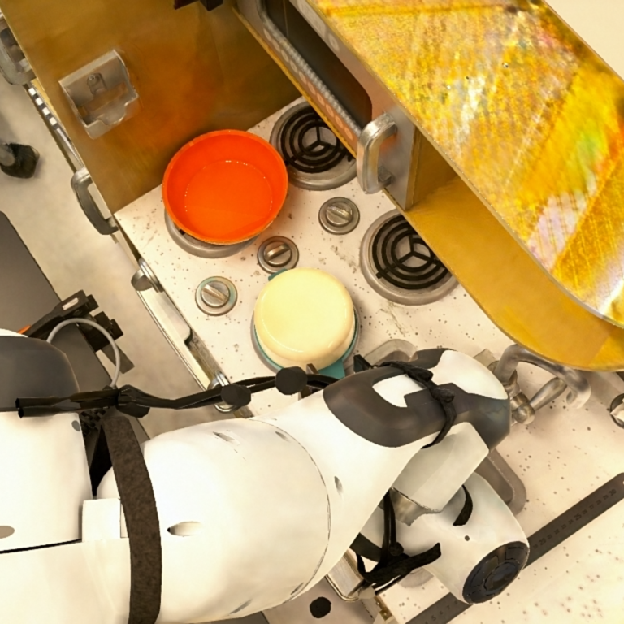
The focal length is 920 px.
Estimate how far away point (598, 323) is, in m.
0.873
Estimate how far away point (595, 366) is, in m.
0.858
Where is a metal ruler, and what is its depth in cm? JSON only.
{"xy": [550, 538], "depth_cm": 104.3}
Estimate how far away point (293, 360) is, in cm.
106.7
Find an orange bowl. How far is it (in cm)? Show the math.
Position in the image: (208, 188)
Edge pixels: (191, 235), (258, 135)
Size in the image = √((258 − 191)² + (235 − 135)²) = 120 px
Real size ≈ 15.8 cm
Depth = focal length × real size ÷ size in the image = 920 × 15.8 ÷ 120 = 121.1 cm
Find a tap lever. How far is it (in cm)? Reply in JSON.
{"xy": [553, 388], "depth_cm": 104.5}
